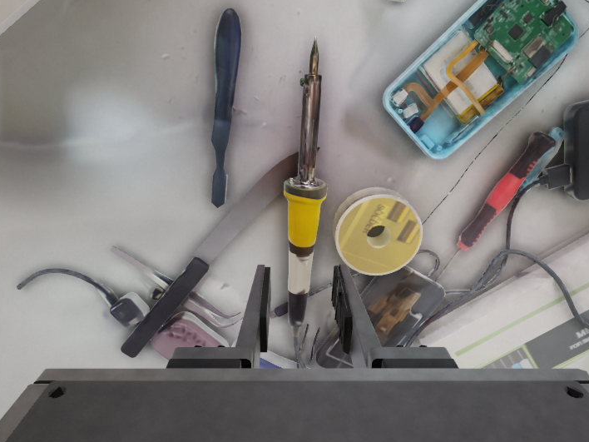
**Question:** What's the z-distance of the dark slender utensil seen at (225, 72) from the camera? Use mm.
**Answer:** approximately 271 mm

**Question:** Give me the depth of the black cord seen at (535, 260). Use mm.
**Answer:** approximately 323 mm

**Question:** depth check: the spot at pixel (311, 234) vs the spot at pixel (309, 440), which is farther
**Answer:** the spot at pixel (311, 234)

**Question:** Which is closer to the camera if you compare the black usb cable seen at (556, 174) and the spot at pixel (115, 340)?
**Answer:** the black usb cable seen at (556, 174)

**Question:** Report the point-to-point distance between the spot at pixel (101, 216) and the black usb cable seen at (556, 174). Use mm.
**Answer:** approximately 340 mm

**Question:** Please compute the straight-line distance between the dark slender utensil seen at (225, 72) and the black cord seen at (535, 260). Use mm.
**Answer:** approximately 267 mm

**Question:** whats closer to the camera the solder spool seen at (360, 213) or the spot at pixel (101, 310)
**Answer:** the solder spool seen at (360, 213)

